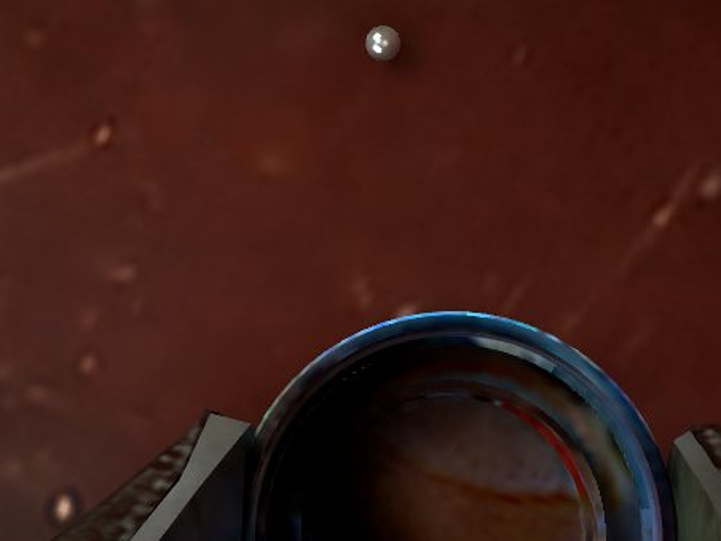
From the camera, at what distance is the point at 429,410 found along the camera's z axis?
0.153 meters

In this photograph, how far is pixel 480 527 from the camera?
151 millimetres

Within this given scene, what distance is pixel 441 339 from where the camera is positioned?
0.146 metres

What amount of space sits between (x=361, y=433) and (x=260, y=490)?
1.4 cm

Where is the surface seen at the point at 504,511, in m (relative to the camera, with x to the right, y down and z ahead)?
(0.015, 0.025, 0.151)

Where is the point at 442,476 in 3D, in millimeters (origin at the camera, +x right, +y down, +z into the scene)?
(9, 21, 152)

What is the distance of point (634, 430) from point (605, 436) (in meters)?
0.013

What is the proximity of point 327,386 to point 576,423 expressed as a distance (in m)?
0.027

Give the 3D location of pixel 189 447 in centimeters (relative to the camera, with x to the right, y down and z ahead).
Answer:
(-1.5, 1.6, 13.2)

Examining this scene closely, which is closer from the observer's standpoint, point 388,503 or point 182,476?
point 182,476

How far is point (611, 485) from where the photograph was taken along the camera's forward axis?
5.95 inches

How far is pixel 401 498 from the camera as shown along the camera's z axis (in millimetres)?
152

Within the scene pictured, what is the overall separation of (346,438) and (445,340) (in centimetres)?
1.5

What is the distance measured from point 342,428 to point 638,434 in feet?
0.100

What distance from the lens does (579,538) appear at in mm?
150

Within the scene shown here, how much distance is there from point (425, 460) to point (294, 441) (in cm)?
1.4

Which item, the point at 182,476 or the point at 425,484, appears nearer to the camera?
the point at 182,476

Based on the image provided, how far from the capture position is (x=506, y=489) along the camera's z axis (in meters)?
0.151

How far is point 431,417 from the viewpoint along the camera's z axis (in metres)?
0.153

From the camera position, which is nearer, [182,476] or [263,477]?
[182,476]

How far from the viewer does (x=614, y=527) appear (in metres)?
0.150
